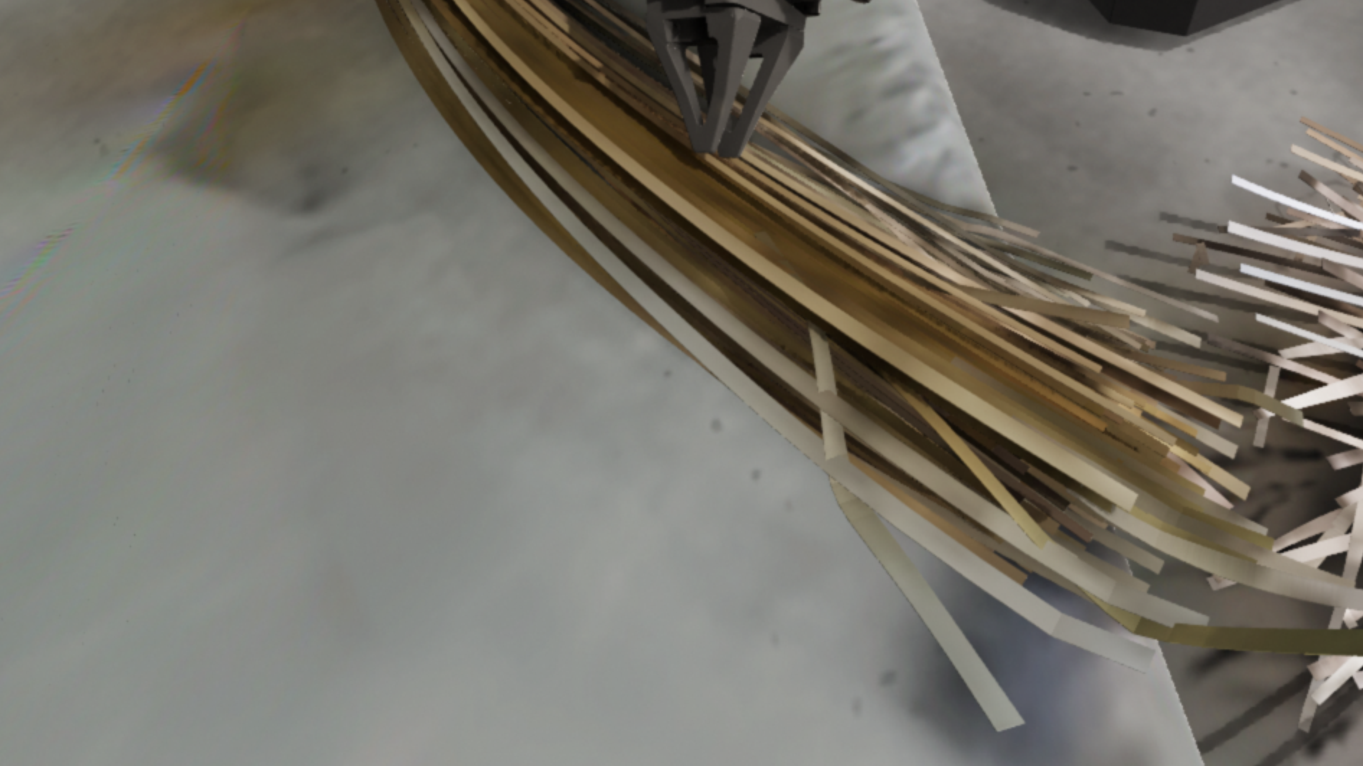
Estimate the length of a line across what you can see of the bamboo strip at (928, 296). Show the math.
Real span ≈ 28.8 cm
Edges: (703, 159), (1174, 445)
Span in pixels = √((1174 - 703)² + (445 - 159)²) = 551 px
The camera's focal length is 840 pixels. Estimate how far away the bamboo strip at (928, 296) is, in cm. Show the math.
Distance = focal length · real span / span in pixels = 840 · 28.8 / 551 = 43.9 cm
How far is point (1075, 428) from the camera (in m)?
0.380
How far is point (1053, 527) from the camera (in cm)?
38.1
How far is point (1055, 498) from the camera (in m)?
0.358
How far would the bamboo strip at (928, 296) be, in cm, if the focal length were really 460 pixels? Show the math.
Distance = focal length · real span / span in pixels = 460 · 28.8 / 551 = 24.0 cm
